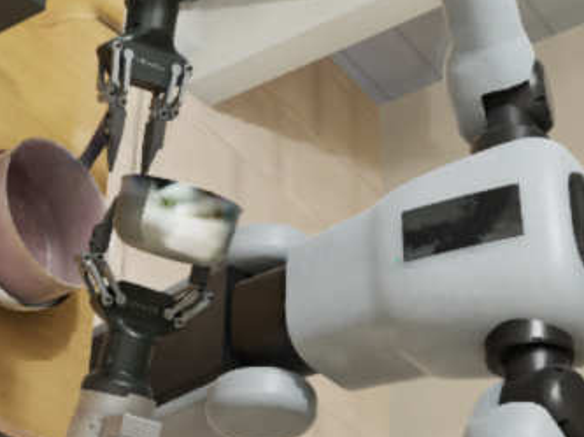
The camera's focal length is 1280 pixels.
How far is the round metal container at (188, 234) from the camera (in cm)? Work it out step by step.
Real size ≈ 11.6 cm
Edge pixels: (115, 204), (232, 237)
Apparent size = √((232 − 115)² + (237 − 204)²) = 122 px
Distance from the camera = focal length × real size / apparent size = 1280 × 11.6 / 122 = 121.7 cm
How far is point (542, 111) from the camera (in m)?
1.587
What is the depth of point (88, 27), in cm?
180.9
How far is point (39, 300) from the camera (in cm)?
149.0
